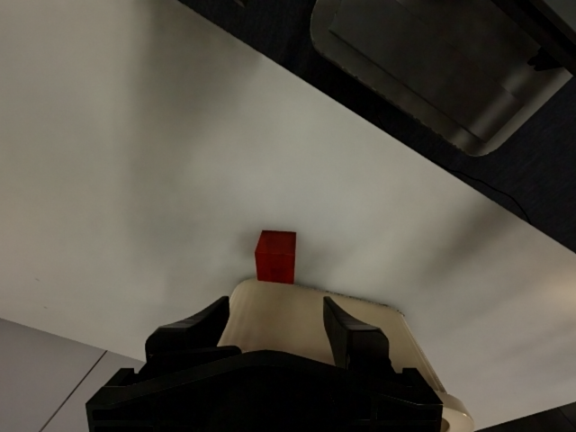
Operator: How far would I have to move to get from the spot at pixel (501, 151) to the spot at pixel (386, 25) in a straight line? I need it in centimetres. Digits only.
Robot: 96.3
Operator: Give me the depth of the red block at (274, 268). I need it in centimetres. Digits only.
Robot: 23.9
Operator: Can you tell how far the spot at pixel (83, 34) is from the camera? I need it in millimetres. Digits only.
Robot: 182
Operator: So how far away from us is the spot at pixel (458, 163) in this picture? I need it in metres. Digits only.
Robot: 0.916
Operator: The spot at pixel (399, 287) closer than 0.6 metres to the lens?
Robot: yep
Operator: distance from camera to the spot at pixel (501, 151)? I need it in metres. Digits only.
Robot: 0.879
